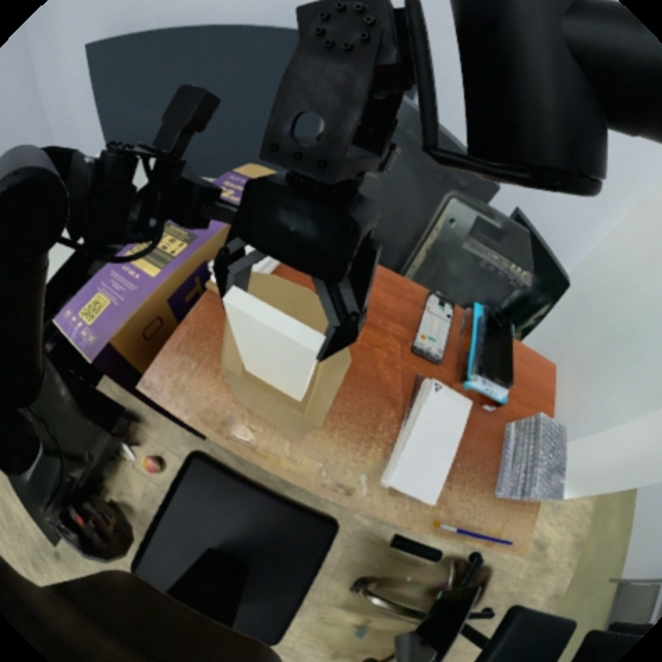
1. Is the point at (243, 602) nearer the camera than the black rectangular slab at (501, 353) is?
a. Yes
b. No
b
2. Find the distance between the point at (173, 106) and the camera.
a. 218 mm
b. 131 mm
a
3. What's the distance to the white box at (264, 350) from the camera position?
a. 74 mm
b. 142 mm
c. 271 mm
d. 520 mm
c
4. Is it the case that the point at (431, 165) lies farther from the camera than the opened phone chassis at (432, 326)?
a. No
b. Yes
a
